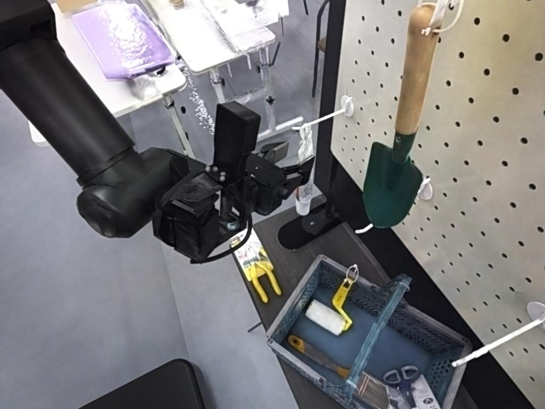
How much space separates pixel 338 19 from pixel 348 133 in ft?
0.589

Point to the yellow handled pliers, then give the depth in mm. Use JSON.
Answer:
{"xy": [253, 264], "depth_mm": 777}

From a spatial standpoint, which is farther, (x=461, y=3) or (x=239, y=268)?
(x=239, y=268)

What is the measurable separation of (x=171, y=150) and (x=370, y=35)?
0.948 feet

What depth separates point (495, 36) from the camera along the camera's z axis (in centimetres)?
24.3

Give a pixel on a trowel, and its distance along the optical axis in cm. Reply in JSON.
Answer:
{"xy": [383, 209], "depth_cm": 32.7}

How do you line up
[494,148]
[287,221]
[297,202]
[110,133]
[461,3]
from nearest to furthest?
[461,3] → [494,148] → [110,133] → [297,202] → [287,221]

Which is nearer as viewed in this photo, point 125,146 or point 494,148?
point 494,148

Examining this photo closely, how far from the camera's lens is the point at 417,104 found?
0.227m

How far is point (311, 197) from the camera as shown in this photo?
2.034ft

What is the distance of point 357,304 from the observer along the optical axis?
70.0 cm

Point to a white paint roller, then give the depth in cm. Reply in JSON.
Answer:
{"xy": [319, 311], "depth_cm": 67.5}

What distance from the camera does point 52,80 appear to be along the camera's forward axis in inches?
12.63

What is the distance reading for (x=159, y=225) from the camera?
1.154 feet

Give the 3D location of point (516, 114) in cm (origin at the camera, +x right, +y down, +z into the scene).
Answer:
(19.8, -7.3, 25.2)

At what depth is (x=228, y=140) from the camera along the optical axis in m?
0.340

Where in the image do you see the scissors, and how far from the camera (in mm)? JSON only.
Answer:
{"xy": [417, 398], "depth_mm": 520}

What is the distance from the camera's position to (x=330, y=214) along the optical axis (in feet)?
2.751

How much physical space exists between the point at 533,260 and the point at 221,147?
1.084 ft

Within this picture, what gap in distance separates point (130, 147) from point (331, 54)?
0.386 meters

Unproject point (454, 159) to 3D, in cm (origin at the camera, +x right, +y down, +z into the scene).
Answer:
(19.4, -4.8, 33.2)
